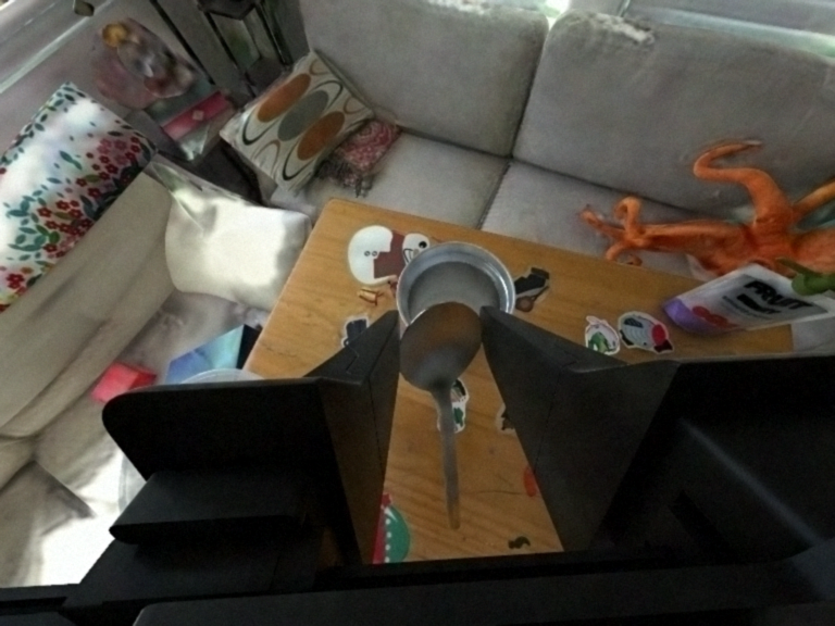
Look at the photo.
Along the approach direction, how far must the gripper still advance to reach the fruit puree pouch located at (742, 302) (cm)? Roughly is fine. Reply in plain English. -> Around 13 centimetres to go.
Give me the side offset to the fruit puree pouch located at (742, 302), measured from the fingertips. Report lengths in cm. Roughly is fine. Reply in plain English. -> That's 31 centimetres to the right.
